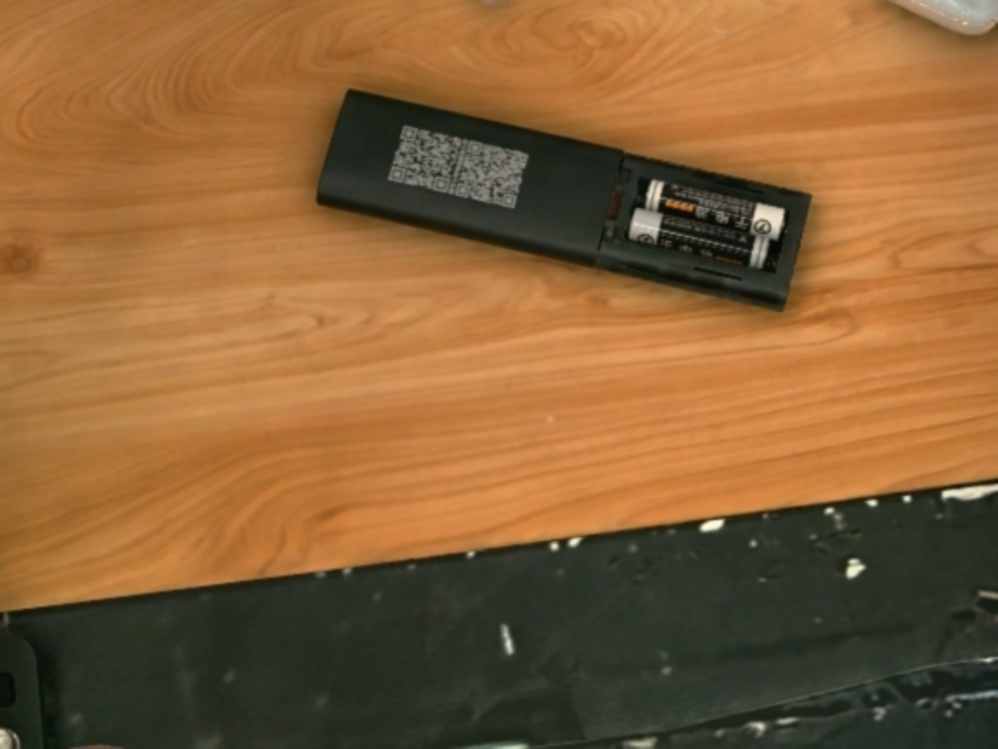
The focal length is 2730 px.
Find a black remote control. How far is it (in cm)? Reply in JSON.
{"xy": [555, 177], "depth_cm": 85.3}
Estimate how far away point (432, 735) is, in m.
0.811
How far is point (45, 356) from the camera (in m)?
0.863
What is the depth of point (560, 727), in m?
0.809
